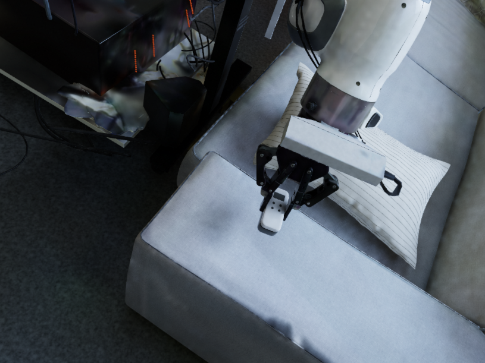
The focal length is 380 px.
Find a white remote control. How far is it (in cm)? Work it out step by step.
Pixel: (271, 223)
Opposite edges: (266, 234), (280, 189)
Apparent size = √((280 - 266)² + (234 - 189)²) = 47 px
True size ≈ 8.1 cm
Distance = focal length × true size / apparent size = 380 × 8.1 / 47 = 65.5 cm
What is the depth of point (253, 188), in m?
0.717
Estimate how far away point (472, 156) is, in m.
1.084
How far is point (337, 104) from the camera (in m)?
0.468
